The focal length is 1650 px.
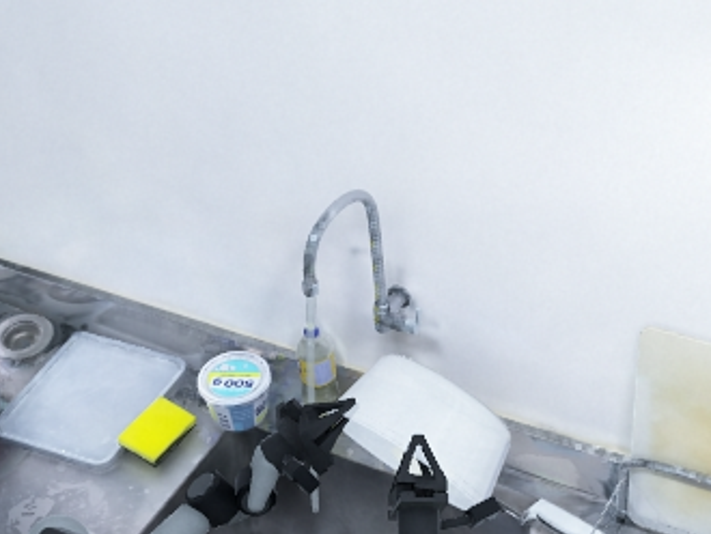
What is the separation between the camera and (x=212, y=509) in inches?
91.08

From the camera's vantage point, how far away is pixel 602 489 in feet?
8.258

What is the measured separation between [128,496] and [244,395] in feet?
0.801

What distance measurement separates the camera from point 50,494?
2639mm

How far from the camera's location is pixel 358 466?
264.1 cm

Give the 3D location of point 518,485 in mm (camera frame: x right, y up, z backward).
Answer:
(254, -342, -2570)

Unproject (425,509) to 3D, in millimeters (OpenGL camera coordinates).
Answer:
(92, -319, -2163)

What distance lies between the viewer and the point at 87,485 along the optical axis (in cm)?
264.8

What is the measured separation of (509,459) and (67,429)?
73.7 centimetres

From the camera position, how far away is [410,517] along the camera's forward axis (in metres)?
2.160

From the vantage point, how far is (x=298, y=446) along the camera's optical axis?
2.278 meters

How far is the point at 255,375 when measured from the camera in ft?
8.858
